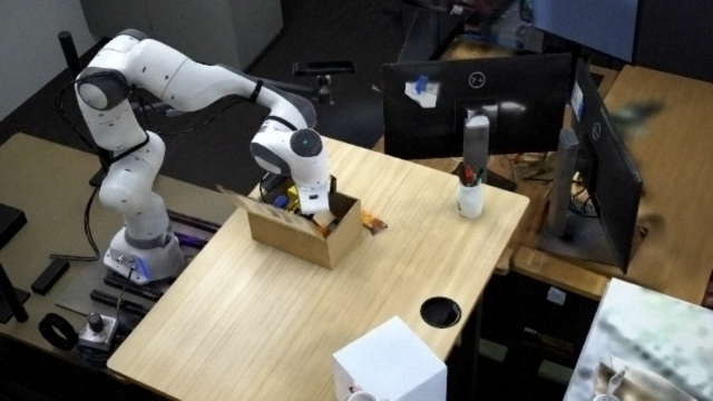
<question>How do the large white box at 677,328 and the surface at 569,103 compare, which is closer to the camera?</question>
<answer>the large white box at 677,328</answer>
<question>What is the depth value of the stop button box at 99,330? Give it in m.</question>
<answer>2.20 meters</answer>
<question>Which is the far one, the surface at 378,340 or the white jar at 469,196?</question>
<answer>the white jar at 469,196</answer>
<question>Next: the monitor at 599,139 or the surface at 126,65, which is closer to the camera?</question>
<answer>the surface at 126,65</answer>
<question>Where along the depth axis is the surface at 694,294, counting from the camera? Give it in m.</question>
<answer>2.37 meters</answer>
